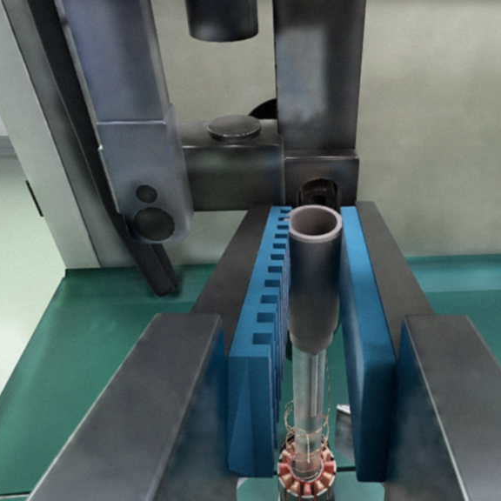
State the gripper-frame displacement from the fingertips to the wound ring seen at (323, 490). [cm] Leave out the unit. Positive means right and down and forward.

[0.3, 8.0, 0.9]

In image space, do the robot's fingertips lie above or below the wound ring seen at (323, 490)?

above

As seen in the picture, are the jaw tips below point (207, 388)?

no

